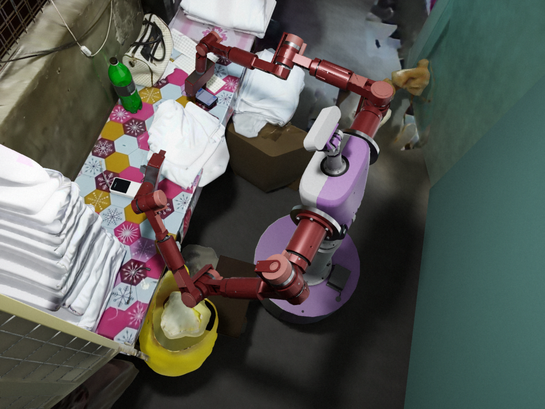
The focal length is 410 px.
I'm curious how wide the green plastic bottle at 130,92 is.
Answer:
9 cm
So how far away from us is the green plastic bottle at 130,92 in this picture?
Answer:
178 cm
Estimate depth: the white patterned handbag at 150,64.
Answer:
189 cm
